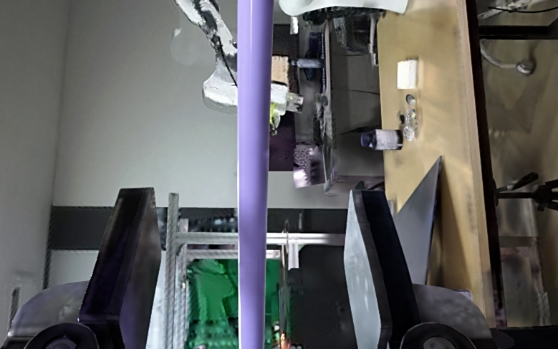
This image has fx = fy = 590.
point <377, 290> z-depth - 104mm
point <137, 216> z-depth - 116mm
point <32, 298> z-depth - 103mm
point <263, 306> z-depth - 151mm
point <19, 321> z-depth - 99mm
point <263, 109> z-depth - 119mm
